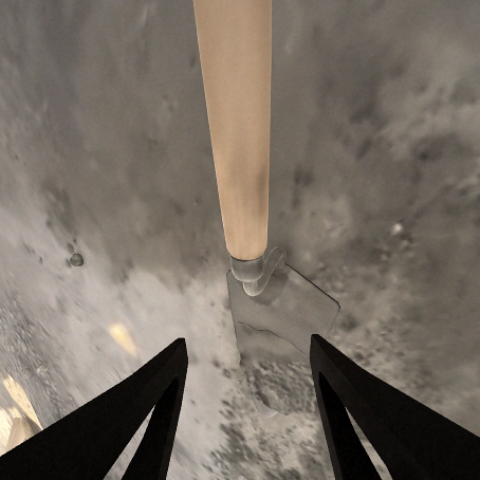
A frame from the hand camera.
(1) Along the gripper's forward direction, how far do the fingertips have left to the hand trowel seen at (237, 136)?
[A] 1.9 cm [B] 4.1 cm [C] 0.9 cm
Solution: [B] 4.1 cm
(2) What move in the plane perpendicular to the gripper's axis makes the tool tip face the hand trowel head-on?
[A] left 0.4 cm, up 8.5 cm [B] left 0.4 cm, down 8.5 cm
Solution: [A] left 0.4 cm, up 8.5 cm
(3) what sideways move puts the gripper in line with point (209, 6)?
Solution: Left 1.3 cm.
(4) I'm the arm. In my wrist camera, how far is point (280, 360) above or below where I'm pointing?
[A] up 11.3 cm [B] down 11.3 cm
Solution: [B] down 11.3 cm
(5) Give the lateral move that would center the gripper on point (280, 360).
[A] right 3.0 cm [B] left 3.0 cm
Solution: [A] right 3.0 cm
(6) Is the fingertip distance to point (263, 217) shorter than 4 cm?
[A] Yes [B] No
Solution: [B] No
